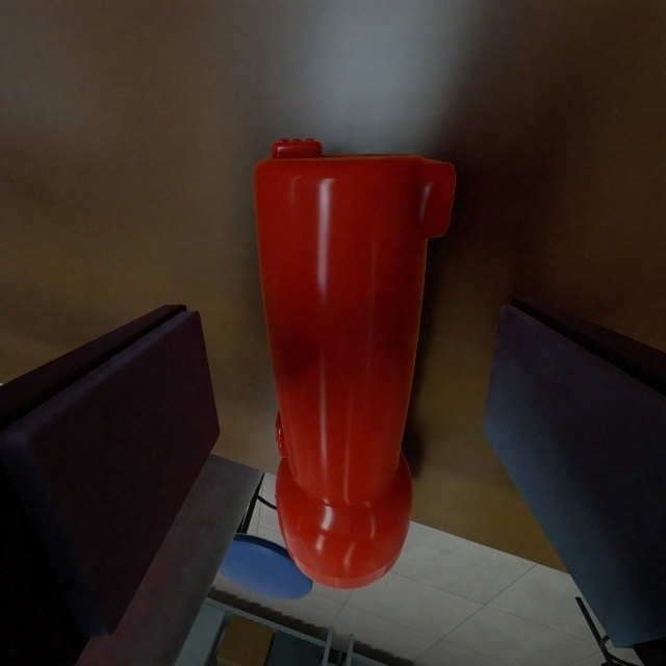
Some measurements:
Between the spot at [389, 314] and the red flashlight at [357, 330], what's the distance? Use metres. -> Around 0.007 m.
Between the spot at [196, 0] and the spot at [486, 392], what's the distance? Use metres. -> Around 0.123 m.
Between the spot at [247, 571] and the spot at [163, 555], what's the distance? Use metres. -> Around 0.963 m.
Between the spot at [168, 213] and the spot at [313, 55], what's the distance? Use metres. -> Around 0.057 m.
How far off is the spot at [196, 0] from whoever took this picture? Use metres. -> Around 0.071 m.
What's the distance from my viewpoint to the red flashlight at [357, 330]? Use metres. -> Around 0.063 m.
how far away is the spot at [163, 555] from the camera in this shot
Use metres. -> Around 0.209 m.
